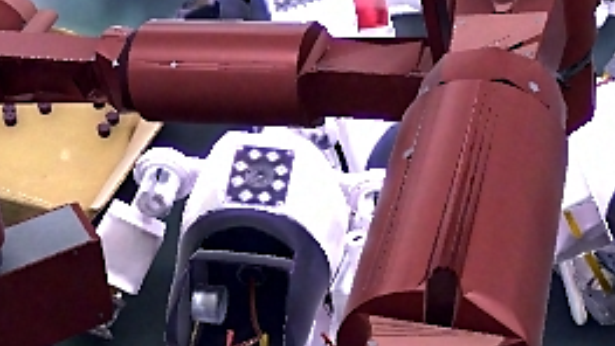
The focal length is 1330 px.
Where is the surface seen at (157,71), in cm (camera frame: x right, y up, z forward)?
(-8.3, 5.7, 74.9)

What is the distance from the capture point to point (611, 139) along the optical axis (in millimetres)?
1017

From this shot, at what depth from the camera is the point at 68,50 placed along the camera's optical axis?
2.602 feet

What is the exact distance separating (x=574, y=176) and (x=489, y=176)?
509 millimetres

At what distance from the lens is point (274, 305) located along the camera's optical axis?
3.275ft

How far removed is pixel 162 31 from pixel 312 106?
0.097 meters

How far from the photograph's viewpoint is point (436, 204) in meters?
0.486

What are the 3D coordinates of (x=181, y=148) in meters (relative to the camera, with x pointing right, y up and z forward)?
(-0.119, 0.023, 1.277)

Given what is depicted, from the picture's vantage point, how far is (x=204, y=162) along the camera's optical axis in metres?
1.032

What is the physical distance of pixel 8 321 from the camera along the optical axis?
0.919 meters

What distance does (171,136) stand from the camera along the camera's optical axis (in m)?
1.290

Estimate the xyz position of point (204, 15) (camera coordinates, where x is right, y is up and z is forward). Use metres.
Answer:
(-0.093, 0.143, 1.214)

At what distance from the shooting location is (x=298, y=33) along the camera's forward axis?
28.60 inches

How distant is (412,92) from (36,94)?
0.244 meters

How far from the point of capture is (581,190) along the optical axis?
97.6 cm
